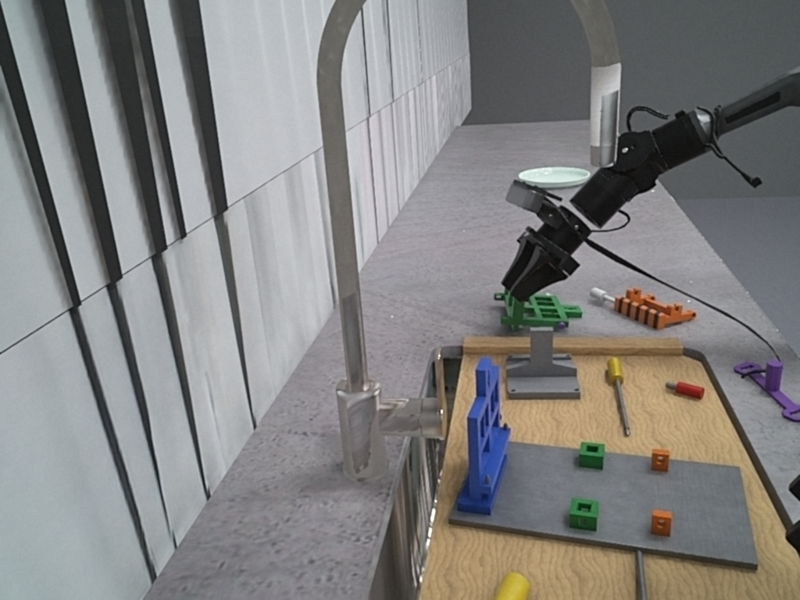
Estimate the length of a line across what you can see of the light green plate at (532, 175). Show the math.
Physical size ≈ 19.1 cm
Edges: (518, 177), (588, 177)
Apparent size = 588 − 518 = 70 px
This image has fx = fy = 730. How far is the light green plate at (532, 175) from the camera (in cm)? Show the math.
Depth = focal length × physical size / apparent size = 730 × 19.1 / 70 = 199.2 cm
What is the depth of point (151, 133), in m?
0.638
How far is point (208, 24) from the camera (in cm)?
75.0
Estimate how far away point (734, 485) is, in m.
0.700
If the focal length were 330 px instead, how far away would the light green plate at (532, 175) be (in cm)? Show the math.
Depth = focal length × physical size / apparent size = 330 × 19.1 / 70 = 90.0 cm
